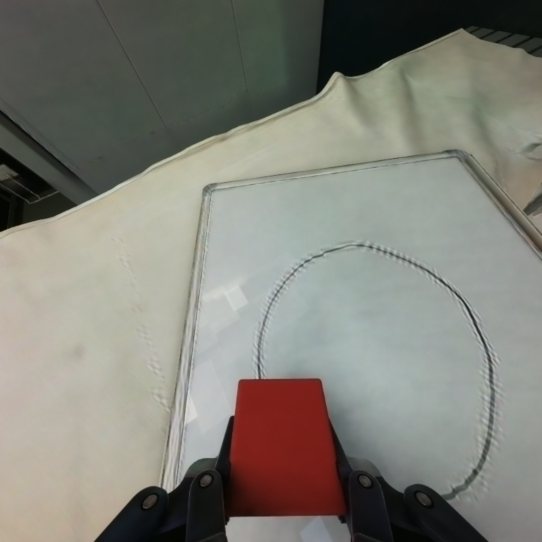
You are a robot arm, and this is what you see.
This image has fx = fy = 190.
How wide is the red cube at x=296, y=449, for grasping purposes in m? No need to be exact.
0.05
So how far away from us is the red cube at x=296, y=449 in this picture in m? No need to be exact.
0.09
